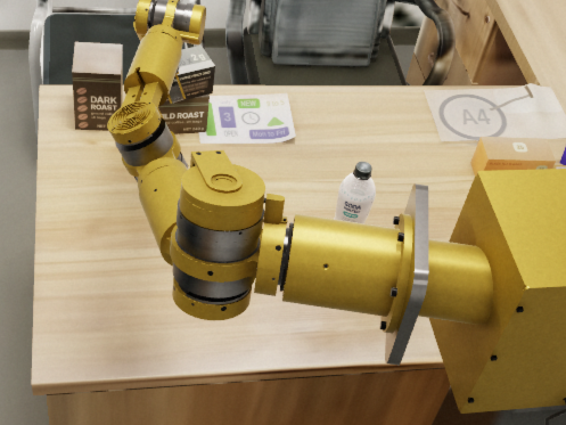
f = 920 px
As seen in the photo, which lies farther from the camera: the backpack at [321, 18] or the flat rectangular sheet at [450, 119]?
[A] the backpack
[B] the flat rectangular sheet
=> A
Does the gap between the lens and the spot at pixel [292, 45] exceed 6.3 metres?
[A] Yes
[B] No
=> B
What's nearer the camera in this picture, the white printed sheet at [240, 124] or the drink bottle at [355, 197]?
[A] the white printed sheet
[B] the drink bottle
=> B
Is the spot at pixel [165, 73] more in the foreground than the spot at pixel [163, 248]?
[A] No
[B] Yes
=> A
